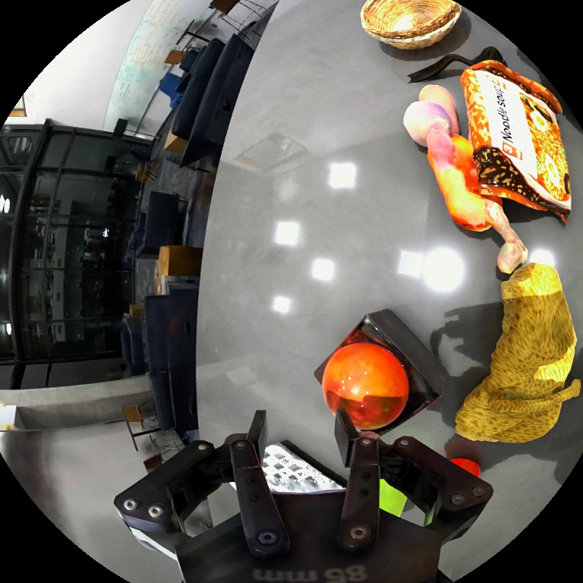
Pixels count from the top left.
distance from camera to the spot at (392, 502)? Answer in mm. 178 millimetres
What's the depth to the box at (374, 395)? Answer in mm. 162 millimetres
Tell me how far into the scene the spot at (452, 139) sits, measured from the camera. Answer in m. 0.152 metres
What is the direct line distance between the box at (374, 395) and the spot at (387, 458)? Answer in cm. 8.3 centimetres
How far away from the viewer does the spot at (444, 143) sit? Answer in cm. 14.4 centimetres
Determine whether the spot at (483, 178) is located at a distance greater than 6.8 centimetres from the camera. Yes
